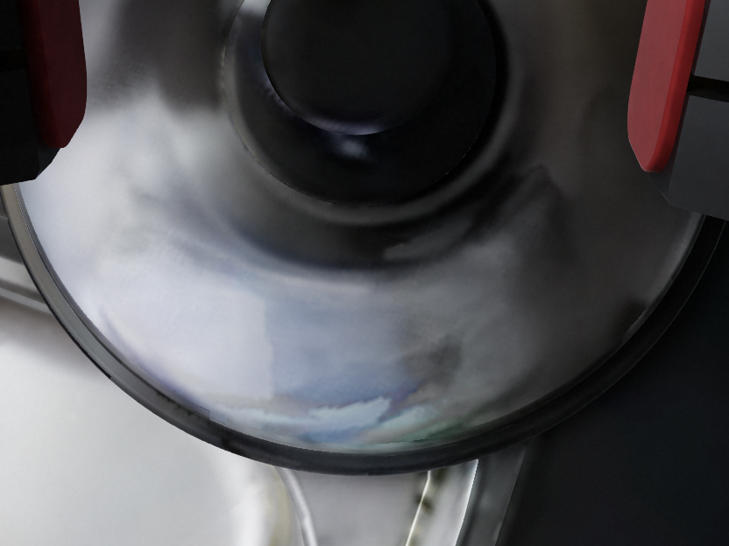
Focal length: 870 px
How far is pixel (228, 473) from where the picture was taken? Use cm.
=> 39.6
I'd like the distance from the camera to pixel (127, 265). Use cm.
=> 21.2
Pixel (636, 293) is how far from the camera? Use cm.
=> 21.1
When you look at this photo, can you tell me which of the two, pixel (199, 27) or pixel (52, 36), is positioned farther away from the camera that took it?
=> pixel (199, 27)
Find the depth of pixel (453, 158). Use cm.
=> 20.4
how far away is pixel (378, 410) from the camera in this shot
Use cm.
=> 20.9
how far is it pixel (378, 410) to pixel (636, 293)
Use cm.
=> 6.8
